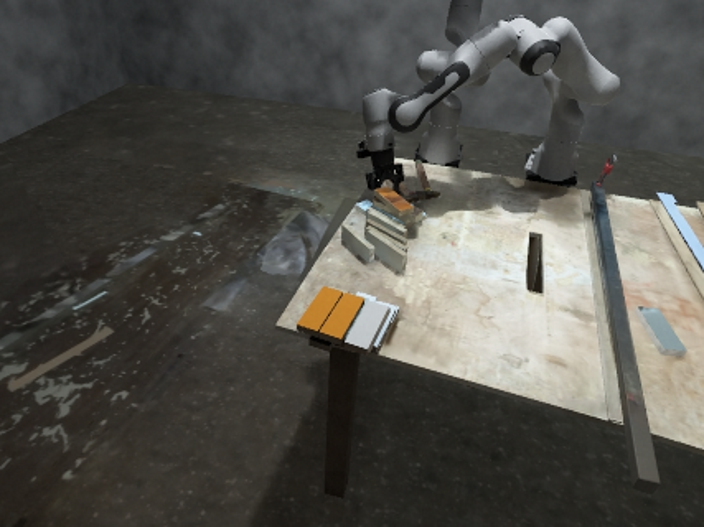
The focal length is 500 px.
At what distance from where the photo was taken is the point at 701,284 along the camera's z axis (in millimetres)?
1384

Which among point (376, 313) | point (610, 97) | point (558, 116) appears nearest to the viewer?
point (376, 313)

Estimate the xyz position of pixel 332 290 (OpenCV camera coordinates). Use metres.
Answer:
(-0.047, 0.064, 1.165)

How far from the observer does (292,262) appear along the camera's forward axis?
2771 mm

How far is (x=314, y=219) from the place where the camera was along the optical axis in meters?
3.168

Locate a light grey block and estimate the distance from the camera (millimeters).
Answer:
(361,328), 1069 millimeters

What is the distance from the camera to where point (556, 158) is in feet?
5.935

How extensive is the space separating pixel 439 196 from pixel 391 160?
0.233 metres

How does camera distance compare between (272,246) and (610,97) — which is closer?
(610,97)

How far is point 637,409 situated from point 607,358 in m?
0.167

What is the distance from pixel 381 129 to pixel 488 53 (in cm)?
36.2

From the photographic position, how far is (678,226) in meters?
1.620

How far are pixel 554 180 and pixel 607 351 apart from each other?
0.862 metres

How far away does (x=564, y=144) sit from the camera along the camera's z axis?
177.5cm

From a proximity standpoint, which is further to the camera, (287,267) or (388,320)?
(287,267)

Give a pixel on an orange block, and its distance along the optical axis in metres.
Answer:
(403, 205), 1.473 metres

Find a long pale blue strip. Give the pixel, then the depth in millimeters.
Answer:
(685, 229), 1606 millimeters

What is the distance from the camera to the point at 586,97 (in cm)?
165.0

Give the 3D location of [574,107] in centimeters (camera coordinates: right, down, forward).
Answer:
(76.5, -53.6, 174.9)

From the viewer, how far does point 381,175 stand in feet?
5.235

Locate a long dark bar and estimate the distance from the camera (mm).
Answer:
[650,480], 870 mm
